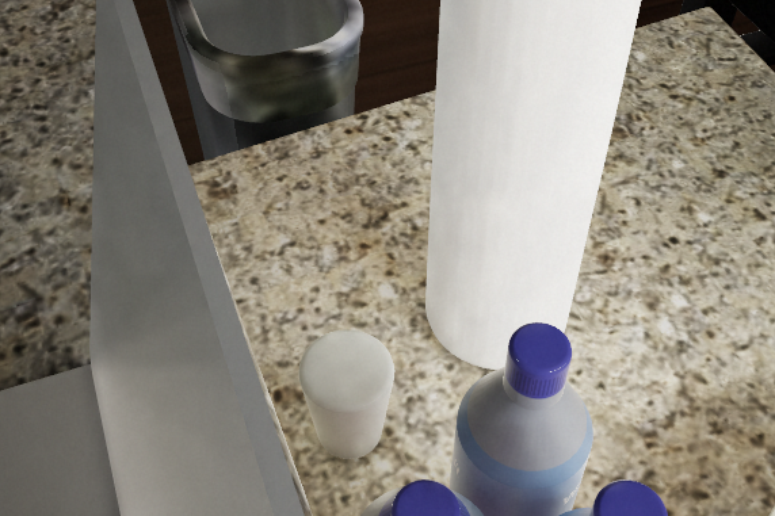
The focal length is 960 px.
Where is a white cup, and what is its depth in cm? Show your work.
Location: (362, 392)
Edge pixels: (307, 407), (394, 378)
Span in pixels = sqrt((394 - 307)^2 + (407 - 378)^2) = 92 px
Actual span: about 4.8 cm
Depth = focal length * actual span / span in pixels = 960 * 4.8 / 92 = 50.1 cm
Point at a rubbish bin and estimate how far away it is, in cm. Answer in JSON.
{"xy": [268, 49], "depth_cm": 124.7}
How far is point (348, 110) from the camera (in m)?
0.976
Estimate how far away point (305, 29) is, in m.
1.099
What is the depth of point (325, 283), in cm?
60.9
